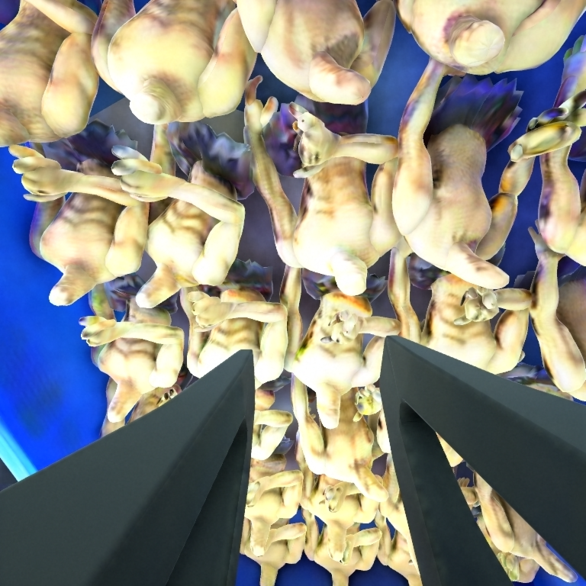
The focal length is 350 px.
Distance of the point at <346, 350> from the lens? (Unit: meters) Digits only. 0.244
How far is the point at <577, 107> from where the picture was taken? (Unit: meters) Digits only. 0.147
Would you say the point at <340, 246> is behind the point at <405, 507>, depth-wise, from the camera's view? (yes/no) Yes
